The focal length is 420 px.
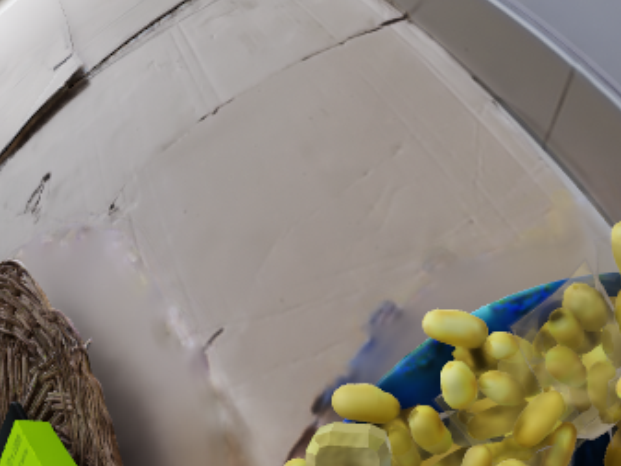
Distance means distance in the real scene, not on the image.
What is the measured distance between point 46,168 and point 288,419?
435 millimetres

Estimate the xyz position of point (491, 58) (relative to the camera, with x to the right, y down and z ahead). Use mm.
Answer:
(162, -159, 328)

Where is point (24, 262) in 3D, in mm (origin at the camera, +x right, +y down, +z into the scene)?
(-340, 36, 414)

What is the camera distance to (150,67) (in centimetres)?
48.9

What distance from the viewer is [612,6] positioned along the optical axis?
18.0 cm

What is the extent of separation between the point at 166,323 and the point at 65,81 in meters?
0.42

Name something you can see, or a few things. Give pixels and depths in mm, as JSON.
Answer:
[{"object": "cardboard sheet", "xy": [19, 43], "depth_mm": 659}]

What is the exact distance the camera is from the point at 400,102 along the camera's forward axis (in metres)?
0.37

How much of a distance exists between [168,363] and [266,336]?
91 millimetres

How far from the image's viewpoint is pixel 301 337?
1.010ft

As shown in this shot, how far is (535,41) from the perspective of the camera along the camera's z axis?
26.0 centimetres

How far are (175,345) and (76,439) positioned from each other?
13.1 cm

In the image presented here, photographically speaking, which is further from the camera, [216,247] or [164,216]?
[164,216]

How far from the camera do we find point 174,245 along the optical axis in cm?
36.8

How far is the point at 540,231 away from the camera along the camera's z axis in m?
0.29

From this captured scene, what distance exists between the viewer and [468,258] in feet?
0.98

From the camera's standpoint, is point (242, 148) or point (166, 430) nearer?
point (166, 430)

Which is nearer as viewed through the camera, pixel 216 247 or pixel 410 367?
pixel 410 367
